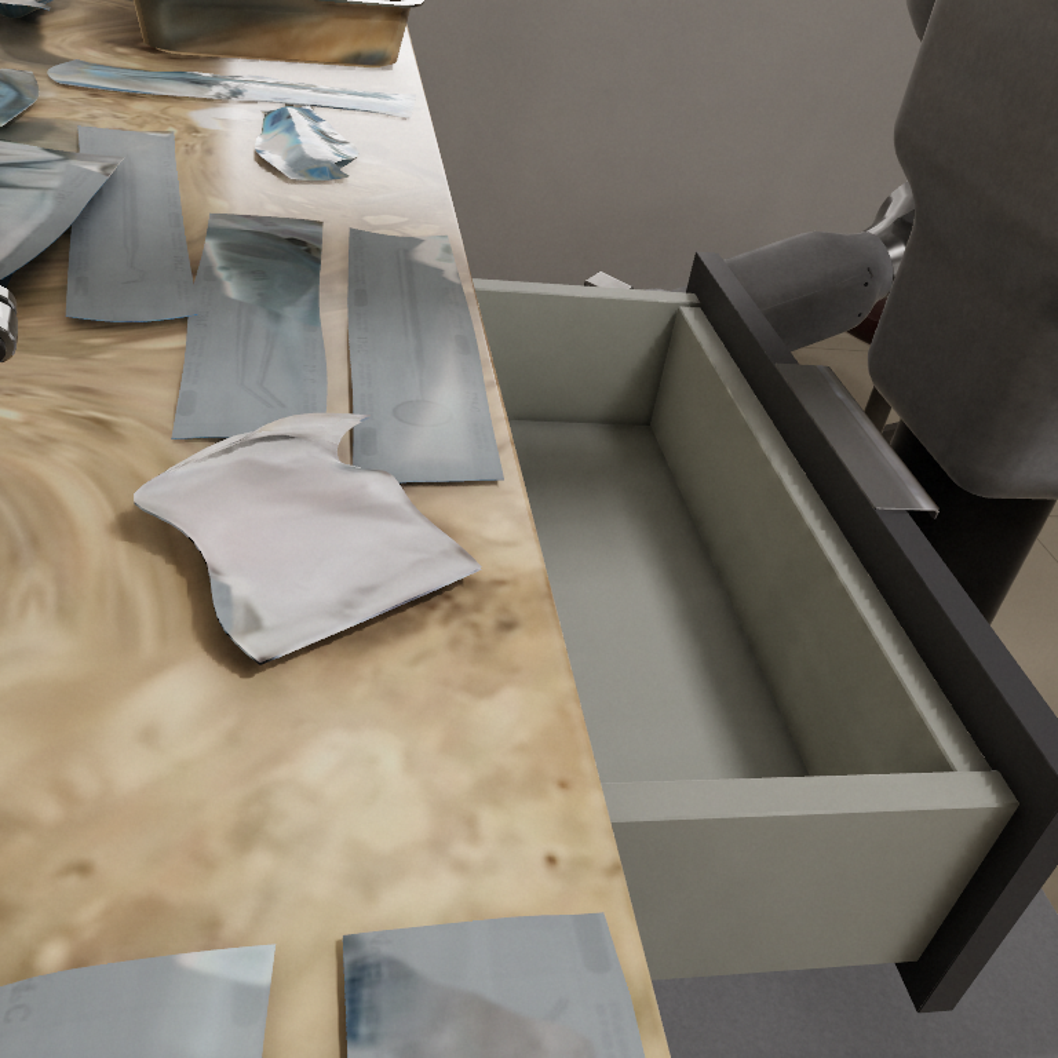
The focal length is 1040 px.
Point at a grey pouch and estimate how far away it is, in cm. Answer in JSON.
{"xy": [250, 277], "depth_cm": 47.3}
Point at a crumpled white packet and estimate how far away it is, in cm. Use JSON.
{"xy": [364, 539], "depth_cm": 32.6}
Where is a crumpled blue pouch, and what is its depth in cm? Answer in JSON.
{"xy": [299, 143], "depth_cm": 61.8}
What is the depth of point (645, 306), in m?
0.74
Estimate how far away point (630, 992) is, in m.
0.23
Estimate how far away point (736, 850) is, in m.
0.39
